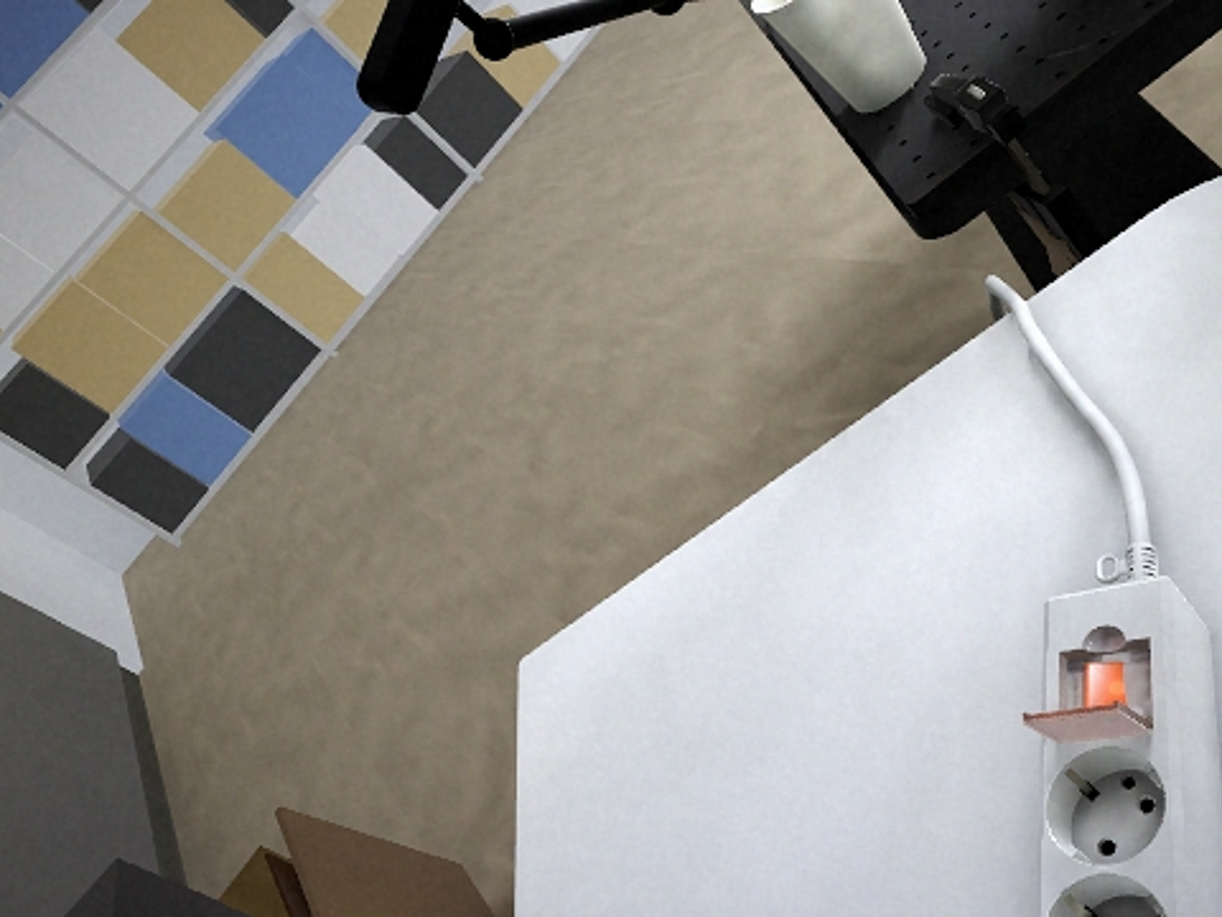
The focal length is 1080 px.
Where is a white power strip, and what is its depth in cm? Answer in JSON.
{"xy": [1101, 788], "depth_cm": 37.1}
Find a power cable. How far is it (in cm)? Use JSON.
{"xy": [994, 291], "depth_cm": 59.9}
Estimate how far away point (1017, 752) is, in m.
0.43
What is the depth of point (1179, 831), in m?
0.33
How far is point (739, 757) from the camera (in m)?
0.52
